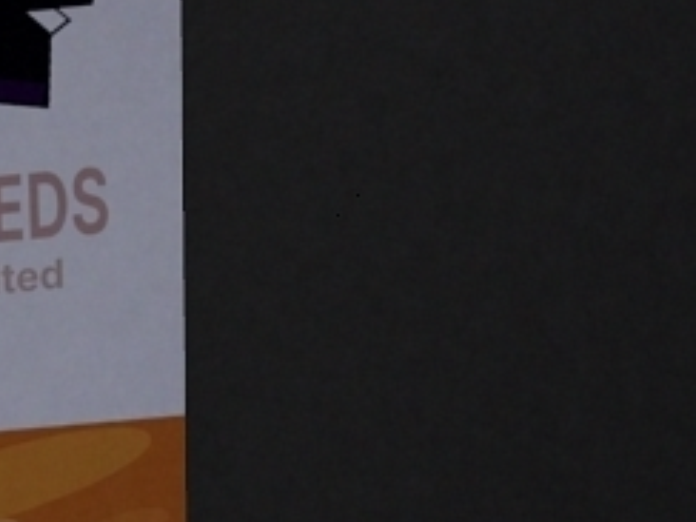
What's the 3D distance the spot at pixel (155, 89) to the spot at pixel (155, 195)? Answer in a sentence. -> They're about 1.0cm apart.
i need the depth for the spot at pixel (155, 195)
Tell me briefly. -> Approximately 44.7cm.
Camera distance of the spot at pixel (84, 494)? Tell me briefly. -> Looks like 43.4cm.
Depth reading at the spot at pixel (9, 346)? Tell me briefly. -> Roughly 44.1cm.
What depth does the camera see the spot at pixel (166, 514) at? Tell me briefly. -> About 43.3cm from the camera.
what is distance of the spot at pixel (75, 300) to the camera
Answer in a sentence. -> Its depth is about 44.3cm.
